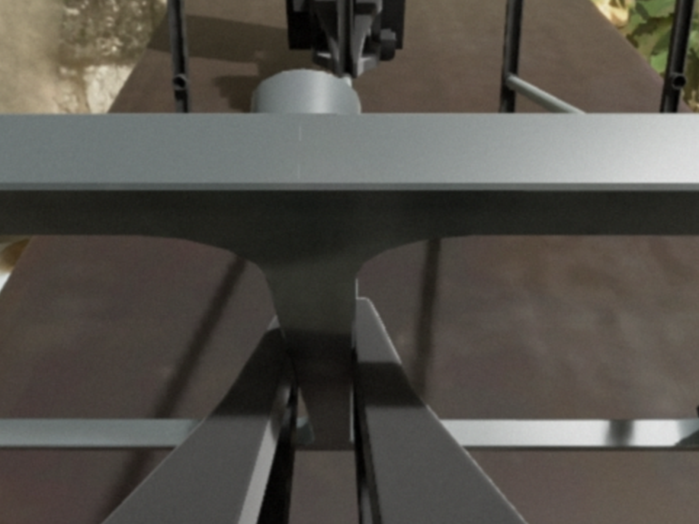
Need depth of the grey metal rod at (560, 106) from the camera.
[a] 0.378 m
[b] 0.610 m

a

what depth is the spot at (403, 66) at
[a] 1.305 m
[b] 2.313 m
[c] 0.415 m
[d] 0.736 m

d

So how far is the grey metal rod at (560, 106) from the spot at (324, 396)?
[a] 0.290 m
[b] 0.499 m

a

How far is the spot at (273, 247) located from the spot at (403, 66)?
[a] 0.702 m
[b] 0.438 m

a

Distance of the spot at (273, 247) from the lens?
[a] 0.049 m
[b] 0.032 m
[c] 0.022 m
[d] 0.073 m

d

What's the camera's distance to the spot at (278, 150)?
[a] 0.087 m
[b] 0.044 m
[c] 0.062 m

c

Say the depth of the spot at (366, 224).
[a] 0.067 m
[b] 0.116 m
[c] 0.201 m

a

